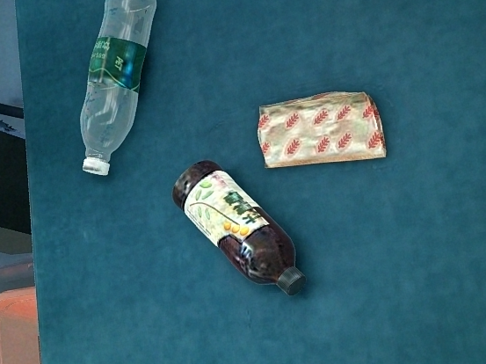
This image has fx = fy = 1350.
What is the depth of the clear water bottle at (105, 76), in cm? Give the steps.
True size ≈ 6.2 cm
Endpoints: (88, 73), (139, 83)
Size in the image = sqrt((139 - 88)^2 + (83 - 73)^2) = 52 px
Distance = focal length * true size / size in the image = 1350 * 6.2 / 52 = 161.0 cm
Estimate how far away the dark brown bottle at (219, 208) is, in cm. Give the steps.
True size ≈ 16.8 cm
Endpoints: (183, 172), (283, 272)
Size in the image = sqrt((283 - 183)^2 + (272 - 172)^2) = 141 px
Distance = focal length * true size / size in the image = 1350 * 16.8 / 141 = 160.9 cm
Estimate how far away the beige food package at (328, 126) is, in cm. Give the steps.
True size ≈ 14.8 cm
Endpoints: (257, 133), (381, 122)
Size in the image = sqrt((381 - 257)^2 + (133 - 122)^2) = 124 px
Distance = focal length * true size / size in the image = 1350 * 14.8 / 124 = 161.1 cm
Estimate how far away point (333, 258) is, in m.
1.506
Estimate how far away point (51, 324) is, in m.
1.669
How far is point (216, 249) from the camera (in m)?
1.578
